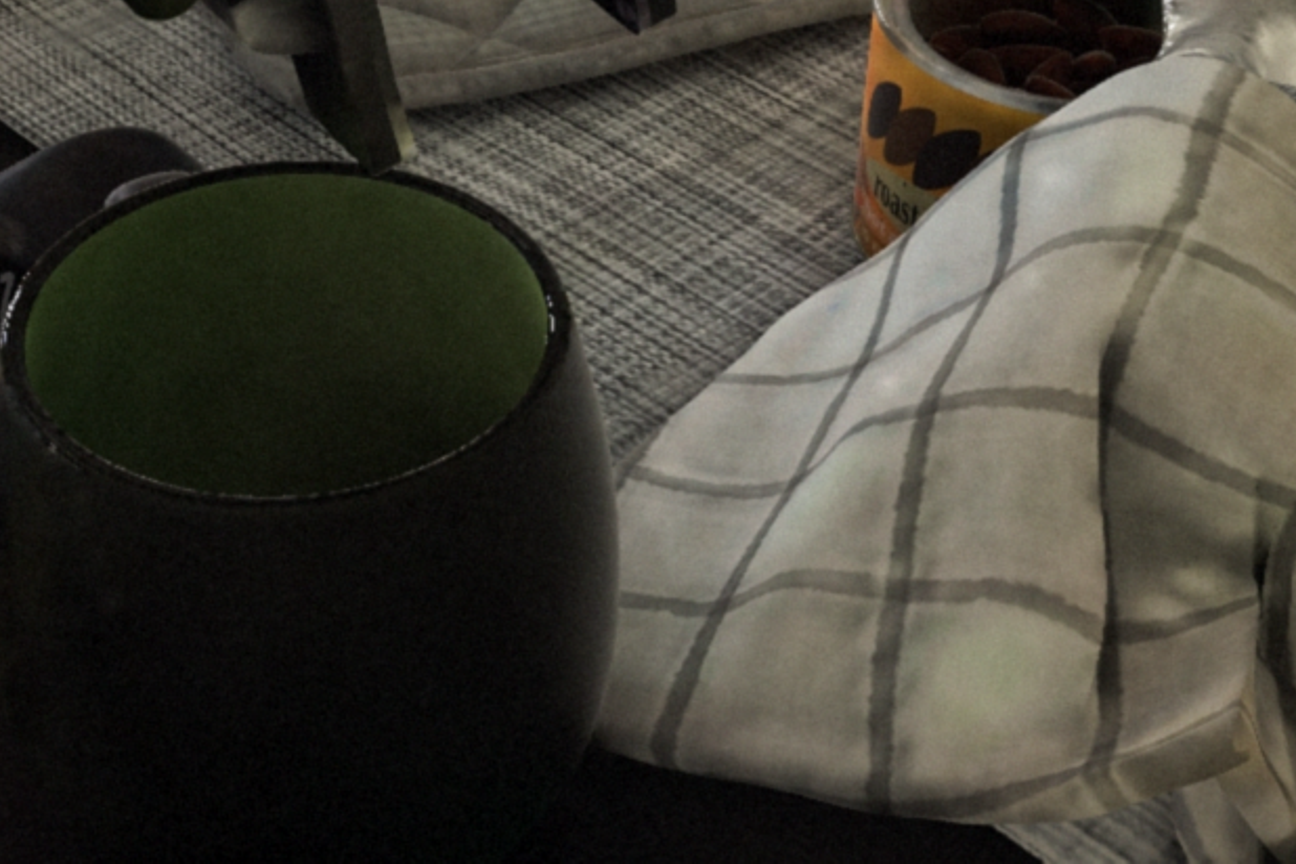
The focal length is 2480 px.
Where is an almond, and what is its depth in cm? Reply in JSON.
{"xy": [1032, 26], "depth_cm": 56.7}
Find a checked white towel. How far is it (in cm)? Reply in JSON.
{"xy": [823, 598], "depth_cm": 43.1}
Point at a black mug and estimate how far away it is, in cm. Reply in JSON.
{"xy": [198, 533], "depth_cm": 35.1}
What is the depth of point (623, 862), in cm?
43.4
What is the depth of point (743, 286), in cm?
56.1
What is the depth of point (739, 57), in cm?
63.8
